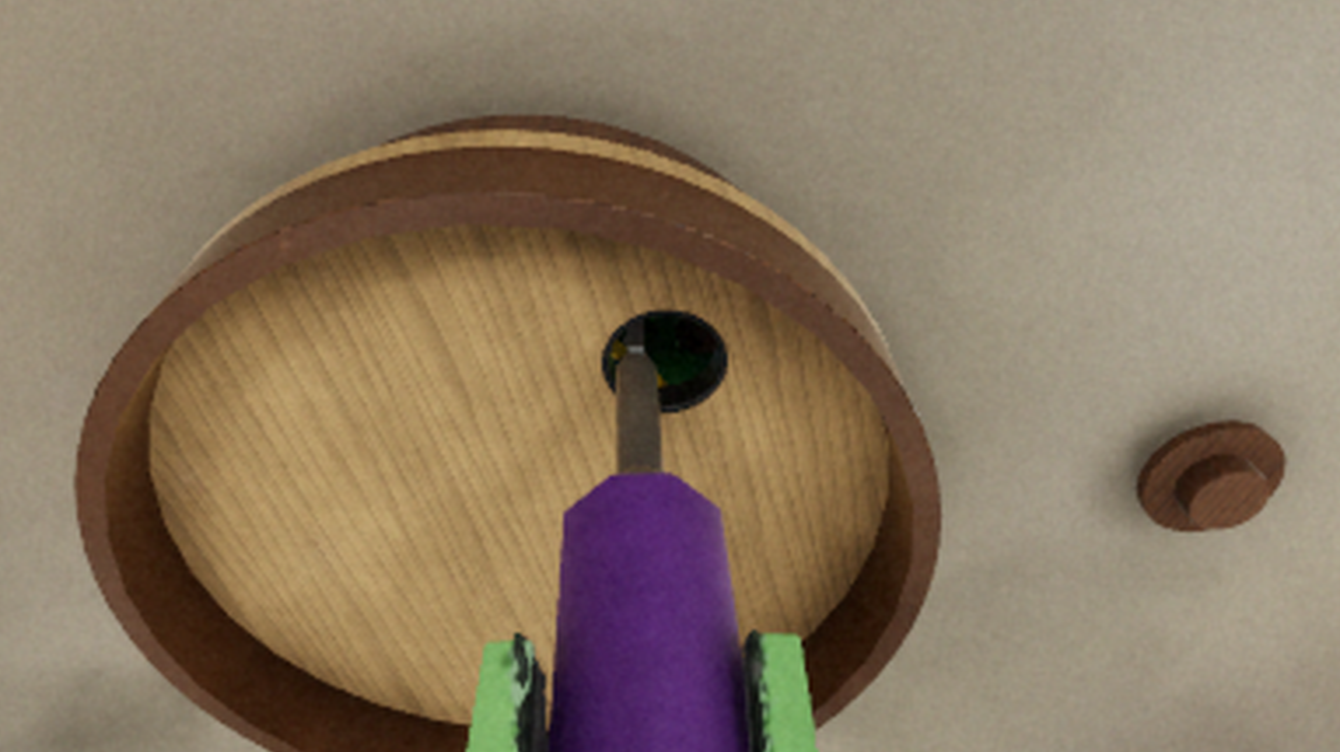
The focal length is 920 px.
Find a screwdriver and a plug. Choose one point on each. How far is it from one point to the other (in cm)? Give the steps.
Screwdriver: at (635, 592), depth ≈ 11.7 cm
Plug: at (1201, 491), depth ≈ 25.0 cm
Gap across the image ≈ 15.6 cm
Depth gap = 25.0 − 11.7 = 13.3 cm
Straight-line distance = √(gap across the image² + depth gap²) = √(15.6² + 13.3²) = 20.5 cm
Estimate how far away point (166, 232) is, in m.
0.226
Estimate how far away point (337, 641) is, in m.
0.232
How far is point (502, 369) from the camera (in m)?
0.188
